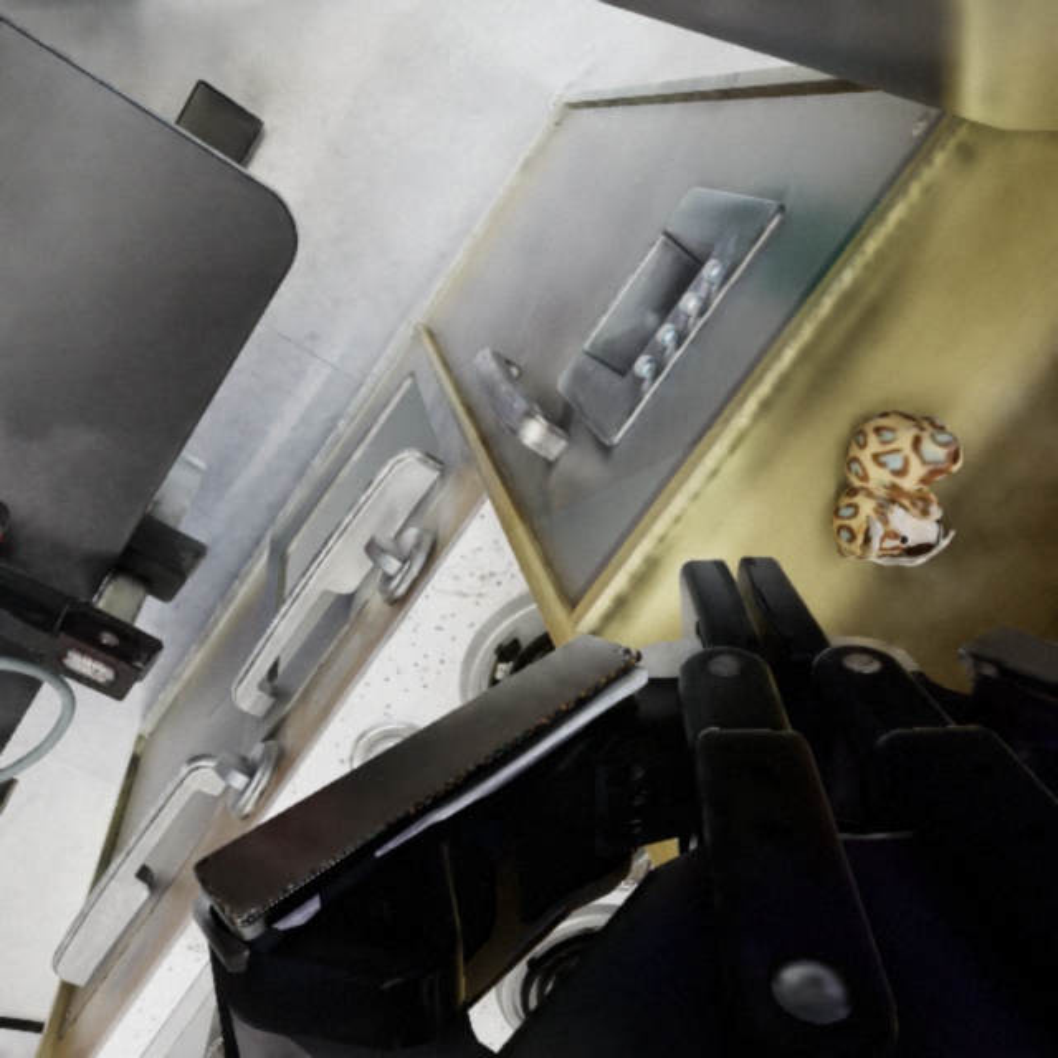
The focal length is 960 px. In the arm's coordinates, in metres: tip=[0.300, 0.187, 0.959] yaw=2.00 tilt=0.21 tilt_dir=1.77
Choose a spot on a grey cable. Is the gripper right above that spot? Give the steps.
Grey cable: at (61, 683)
Going straight down, the gripper lands at: (394, 203)
Gap right in the picture ≈ -0.181 m
Gap up in the picture ≈ -0.113 m
Picture right, in the arm's axes = (cos(yaw), sin(yaw)) = (cos(2.00), sin(2.00)) = (-0.416, 0.909)
Picture up, in the arm's axes = (-sin(yaw), cos(yaw)) = (-0.909, -0.416)
Move = gap right × picture right + gap up × picture up = -0.181 × (-0.416, 0.909) + (-0.113) × (-0.909, -0.416) = (0.178, -0.118) m
New position = tip + move = (0.300, 0.187) + (0.178, -0.118) = (0.478, 0.069) m
Distance to move = √(0.178² + (-0.118)²) = 0.214 m
Lined up (within 0.02 m)? 0.214 ≥ 0.02, so no
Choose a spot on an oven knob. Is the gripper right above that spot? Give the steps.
Oven knob: at (390, 556)
Going straight down, the gripper lands at: (394, 203)
Gap right in the picture ≈ -0.049 m
Gap up in the picture ≈ -0.169 m
Picture right, in the arm's axes = (cos(yaw), sin(yaw)) = (cos(2.00), sin(2.00)) = (-0.416, 0.909)
Picture up, in the arm's axes = (-sin(yaw), cos(yaw)) = (-0.909, -0.416)
Move = gap right × picture right + gap up × picture up = -0.049 × (-0.416, 0.909) + (-0.169) × (-0.909, -0.416) = (0.174, 0.026) m
New position = tip + move = (0.300, 0.187) + (0.174, 0.026) = (0.474, 0.213) m
Distance to move = √(0.174² + 0.026²) = 0.176 m
Lined up (within 0.02 m)? 0.176 ≥ 0.02, so no
